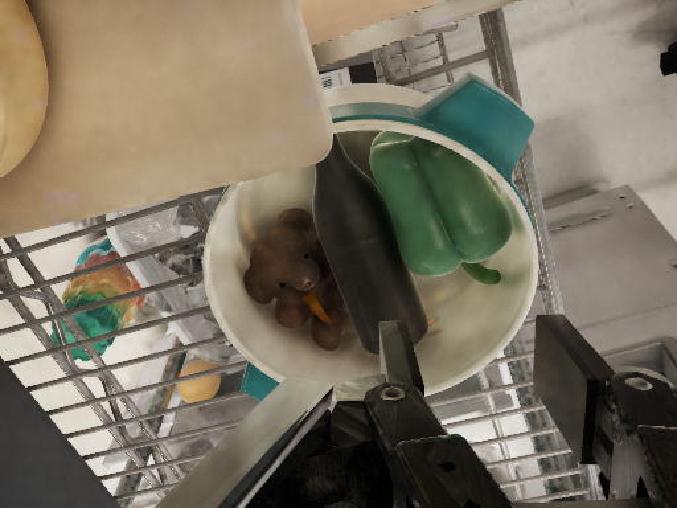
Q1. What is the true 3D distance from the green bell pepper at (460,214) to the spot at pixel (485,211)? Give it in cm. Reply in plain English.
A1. About 1.0 cm, straight-line.

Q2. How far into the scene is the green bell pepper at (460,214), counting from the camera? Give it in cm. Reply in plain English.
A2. About 23.3 cm.

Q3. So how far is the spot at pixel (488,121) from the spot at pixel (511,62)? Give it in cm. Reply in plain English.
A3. Approximately 5.2 cm.

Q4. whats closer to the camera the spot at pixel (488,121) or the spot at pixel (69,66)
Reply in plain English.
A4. the spot at pixel (69,66)

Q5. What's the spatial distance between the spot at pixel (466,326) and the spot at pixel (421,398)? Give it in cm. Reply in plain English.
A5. 15.6 cm or so.

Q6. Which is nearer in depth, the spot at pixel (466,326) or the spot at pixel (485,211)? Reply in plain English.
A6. Going with the spot at pixel (485,211).

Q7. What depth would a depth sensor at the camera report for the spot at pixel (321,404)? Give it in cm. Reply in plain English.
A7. Close to 11.6 cm.

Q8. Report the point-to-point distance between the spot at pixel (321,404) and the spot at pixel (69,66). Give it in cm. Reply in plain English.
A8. About 9.6 cm apart.

